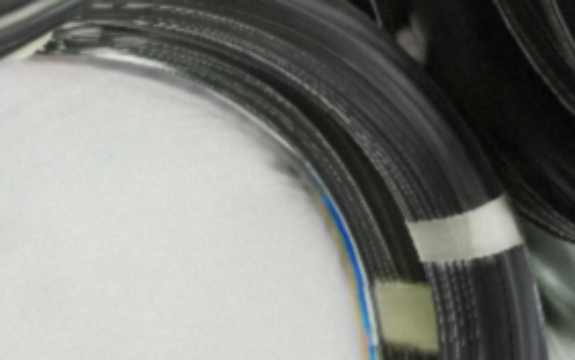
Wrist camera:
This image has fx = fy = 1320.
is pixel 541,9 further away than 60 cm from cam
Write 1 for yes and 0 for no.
0
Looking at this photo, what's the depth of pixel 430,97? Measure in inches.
15.7 in
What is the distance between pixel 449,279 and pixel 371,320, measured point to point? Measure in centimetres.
6.5 cm
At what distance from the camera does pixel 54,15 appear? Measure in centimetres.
17.7 cm
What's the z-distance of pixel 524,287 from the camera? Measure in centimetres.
40.3 cm
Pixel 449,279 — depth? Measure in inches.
16.5 in
